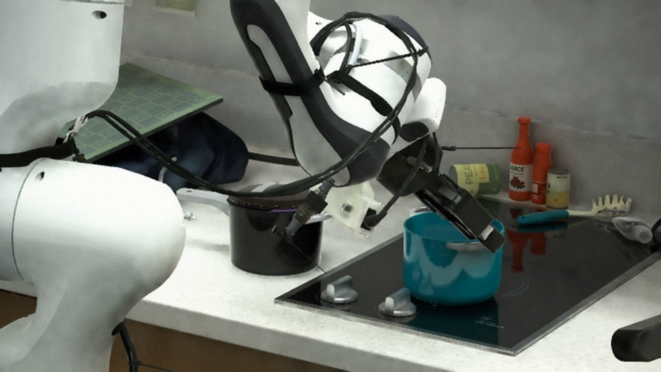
Query: camera to the stove knob at pixel x=400, y=305 distance pls
Give it in metres.
Result: 2.41 meters
Query: What's the spatial distance between the small cylindrical container at pixel x=555, y=201 and the red bottle at pixel x=519, y=180? Give it in metres.
Result: 0.06 meters
Query: how far point x=47, y=89 from the stove knob at pixel x=400, y=305
Give it in metres.
Result: 0.70 meters
